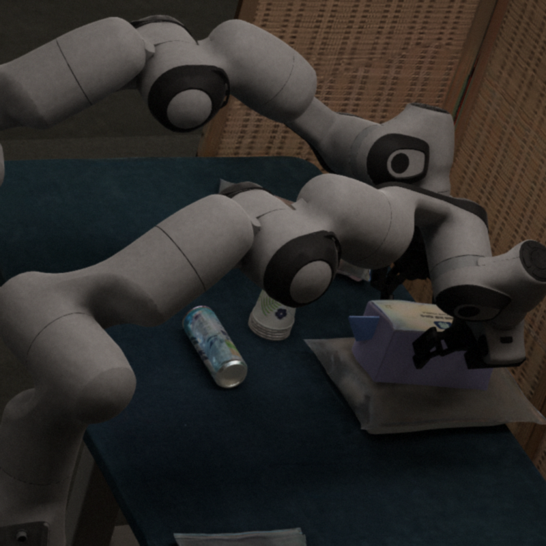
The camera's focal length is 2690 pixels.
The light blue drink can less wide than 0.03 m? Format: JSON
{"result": false}
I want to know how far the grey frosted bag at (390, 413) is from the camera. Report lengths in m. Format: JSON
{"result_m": 4.18}
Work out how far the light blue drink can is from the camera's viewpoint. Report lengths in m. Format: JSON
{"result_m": 4.17}
